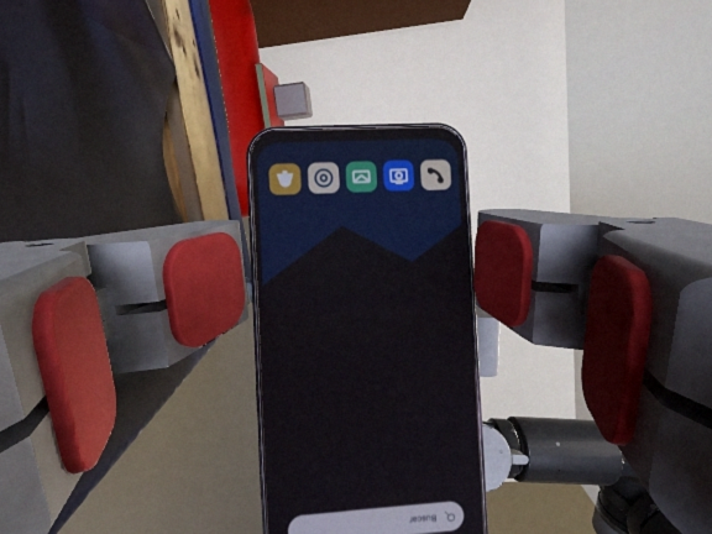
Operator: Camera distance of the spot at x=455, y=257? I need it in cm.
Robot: 14.3 cm
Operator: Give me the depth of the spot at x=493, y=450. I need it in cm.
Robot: 46.0 cm
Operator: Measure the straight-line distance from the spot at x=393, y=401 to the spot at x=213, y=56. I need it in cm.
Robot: 50.6 cm
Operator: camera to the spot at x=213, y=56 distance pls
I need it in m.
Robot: 0.489 m
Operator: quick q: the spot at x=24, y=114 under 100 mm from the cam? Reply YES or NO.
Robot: NO
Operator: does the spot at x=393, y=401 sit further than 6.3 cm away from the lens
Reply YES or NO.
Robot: YES
